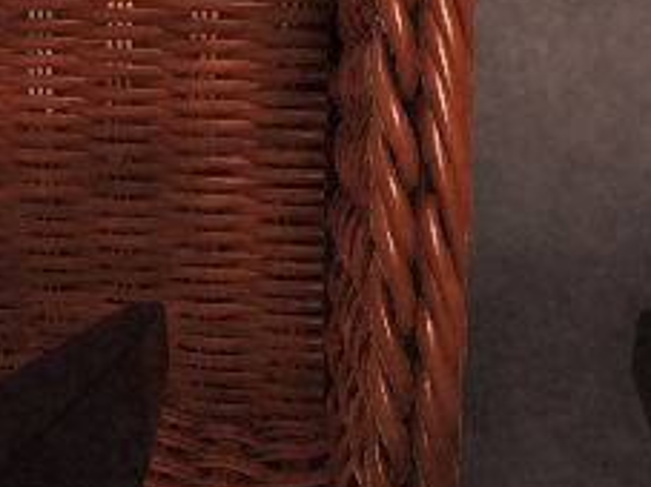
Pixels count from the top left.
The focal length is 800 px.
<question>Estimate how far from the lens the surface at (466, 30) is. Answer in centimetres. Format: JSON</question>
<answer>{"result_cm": 11.2}</answer>
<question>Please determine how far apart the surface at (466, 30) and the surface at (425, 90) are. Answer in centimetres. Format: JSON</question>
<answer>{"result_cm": 1.0}</answer>
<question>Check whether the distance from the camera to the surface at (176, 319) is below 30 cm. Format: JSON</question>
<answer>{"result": true}</answer>
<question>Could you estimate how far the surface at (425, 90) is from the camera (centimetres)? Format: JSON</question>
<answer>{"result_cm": 11.4}</answer>
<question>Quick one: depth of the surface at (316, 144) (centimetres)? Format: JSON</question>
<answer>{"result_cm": 18.2}</answer>
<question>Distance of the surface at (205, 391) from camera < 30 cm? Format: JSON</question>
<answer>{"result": true}</answer>
